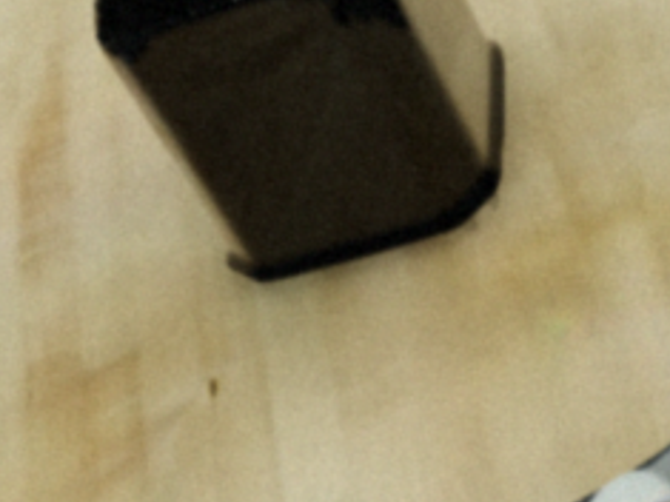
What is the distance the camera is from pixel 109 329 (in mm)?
989

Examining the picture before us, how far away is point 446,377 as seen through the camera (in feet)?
2.90

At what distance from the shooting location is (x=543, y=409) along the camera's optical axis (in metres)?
0.85

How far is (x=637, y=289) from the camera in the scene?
87.4 centimetres

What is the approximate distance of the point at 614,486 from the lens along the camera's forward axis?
733 millimetres

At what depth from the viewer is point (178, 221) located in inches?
40.18

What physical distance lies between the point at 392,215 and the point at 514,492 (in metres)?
0.15

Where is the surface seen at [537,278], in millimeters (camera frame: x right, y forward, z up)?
(76, 901, -10)

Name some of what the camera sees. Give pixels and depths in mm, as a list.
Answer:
- black square jar [357, 104]: 897 mm

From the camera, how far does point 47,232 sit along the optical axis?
105.6cm

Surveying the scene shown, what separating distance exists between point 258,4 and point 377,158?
8.5cm

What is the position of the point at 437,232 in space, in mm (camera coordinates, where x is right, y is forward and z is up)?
(40, 936, 7)

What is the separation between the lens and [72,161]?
108.5 cm
